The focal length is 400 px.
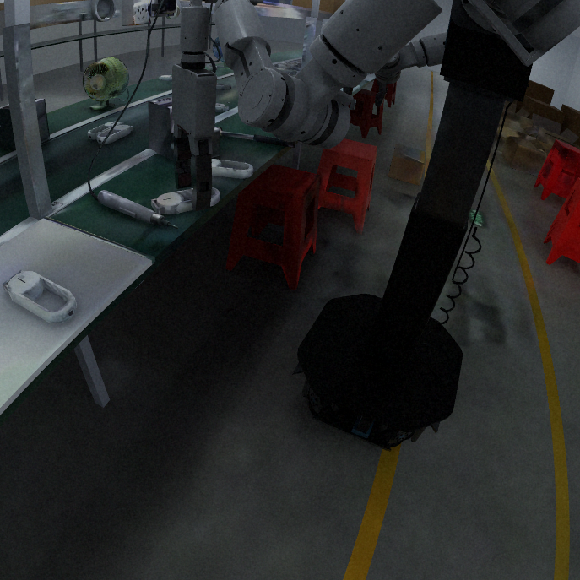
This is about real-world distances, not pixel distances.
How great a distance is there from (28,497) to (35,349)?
2.727ft

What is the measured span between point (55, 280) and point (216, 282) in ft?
4.037

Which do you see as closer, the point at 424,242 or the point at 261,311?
the point at 424,242

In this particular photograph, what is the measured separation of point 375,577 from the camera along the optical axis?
35.88 inches

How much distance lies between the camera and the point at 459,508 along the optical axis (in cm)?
109.2

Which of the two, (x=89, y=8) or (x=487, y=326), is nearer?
(x=89, y=8)

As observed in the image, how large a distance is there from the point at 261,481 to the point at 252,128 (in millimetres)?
1193

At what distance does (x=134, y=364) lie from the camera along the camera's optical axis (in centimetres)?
139.6

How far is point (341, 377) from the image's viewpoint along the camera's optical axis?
1152 millimetres

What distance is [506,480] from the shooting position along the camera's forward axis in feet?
3.845

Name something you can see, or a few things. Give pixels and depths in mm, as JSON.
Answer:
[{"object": "green fan", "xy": [113, 77], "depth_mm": 1325}, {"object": "red stool", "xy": [274, 202], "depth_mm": 1642}]

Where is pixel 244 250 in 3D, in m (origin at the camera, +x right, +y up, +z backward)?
(-0.211, 0.183, -1.816)

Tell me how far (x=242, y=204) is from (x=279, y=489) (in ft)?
3.794

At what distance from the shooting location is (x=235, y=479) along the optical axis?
111.9 cm

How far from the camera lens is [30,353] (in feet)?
1.554

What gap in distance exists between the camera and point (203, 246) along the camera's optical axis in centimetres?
203.5

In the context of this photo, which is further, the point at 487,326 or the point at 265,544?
the point at 487,326

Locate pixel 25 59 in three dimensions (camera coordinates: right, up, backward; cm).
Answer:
(-50.1, 43.7, -54.4)
